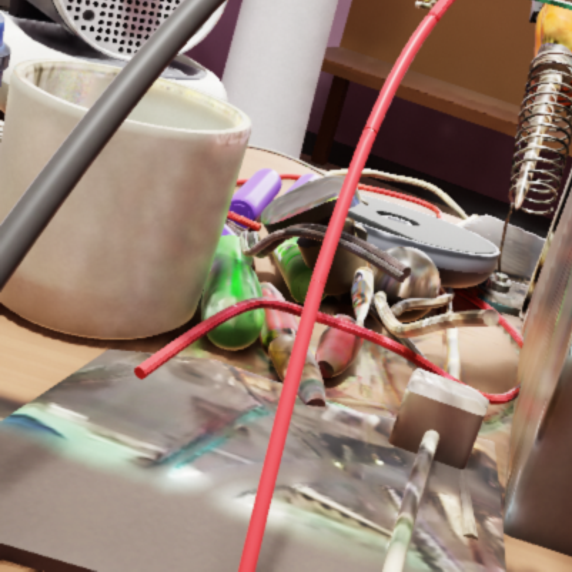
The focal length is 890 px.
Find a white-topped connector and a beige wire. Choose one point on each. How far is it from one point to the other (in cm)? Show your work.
White-topped connector: pixel (437, 398), depth ≈ 26.6 cm
Beige wire: pixel (438, 320), depth ≈ 27.2 cm
Gap across the image ≈ 2.3 cm
Depth gap = 27.2 - 26.6 = 0.6 cm
Distance = sqrt(gap across the image^2 + depth gap^2) = sqrt(2.3^2 + 0.6^2) = 2.4 cm
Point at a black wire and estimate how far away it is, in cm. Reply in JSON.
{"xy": [405, 268], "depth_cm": 25.1}
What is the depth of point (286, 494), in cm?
23.3
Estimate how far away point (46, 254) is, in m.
0.28
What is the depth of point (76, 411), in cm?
24.2
